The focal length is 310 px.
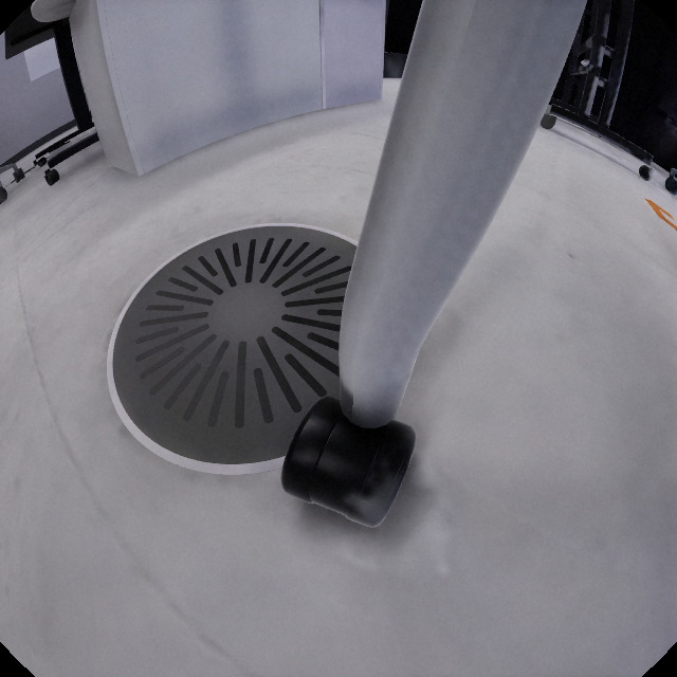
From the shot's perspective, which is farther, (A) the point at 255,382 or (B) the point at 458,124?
(A) the point at 255,382

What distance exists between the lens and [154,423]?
0.549ft

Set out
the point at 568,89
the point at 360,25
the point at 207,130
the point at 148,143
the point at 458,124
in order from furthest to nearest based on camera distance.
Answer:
the point at 568,89 → the point at 360,25 → the point at 207,130 → the point at 148,143 → the point at 458,124

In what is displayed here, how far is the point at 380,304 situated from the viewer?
6.5 centimetres

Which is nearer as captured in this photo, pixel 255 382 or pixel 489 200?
pixel 489 200

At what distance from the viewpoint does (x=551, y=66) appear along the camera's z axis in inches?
0.94

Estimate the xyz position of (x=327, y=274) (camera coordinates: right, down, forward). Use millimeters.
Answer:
(-9, -51, 246)

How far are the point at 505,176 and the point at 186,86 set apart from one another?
625mm

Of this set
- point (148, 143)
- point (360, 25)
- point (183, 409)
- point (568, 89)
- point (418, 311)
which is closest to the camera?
point (418, 311)

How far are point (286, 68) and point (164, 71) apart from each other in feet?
0.93

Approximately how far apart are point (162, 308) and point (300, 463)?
0.19 metres

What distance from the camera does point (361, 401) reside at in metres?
0.10

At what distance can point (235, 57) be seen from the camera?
1.341 ft

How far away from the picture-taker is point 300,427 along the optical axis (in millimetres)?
121

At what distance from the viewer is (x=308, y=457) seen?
4.52 inches

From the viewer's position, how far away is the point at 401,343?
0.238 ft

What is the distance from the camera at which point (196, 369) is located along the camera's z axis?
19.2 cm

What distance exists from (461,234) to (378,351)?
36mm

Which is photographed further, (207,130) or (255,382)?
(207,130)

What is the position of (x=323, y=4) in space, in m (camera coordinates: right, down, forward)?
(-0.035, -0.767, 0.423)

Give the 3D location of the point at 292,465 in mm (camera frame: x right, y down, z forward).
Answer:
(-18, 50, 116)

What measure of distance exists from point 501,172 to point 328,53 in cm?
83.6

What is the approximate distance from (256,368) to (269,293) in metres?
0.07
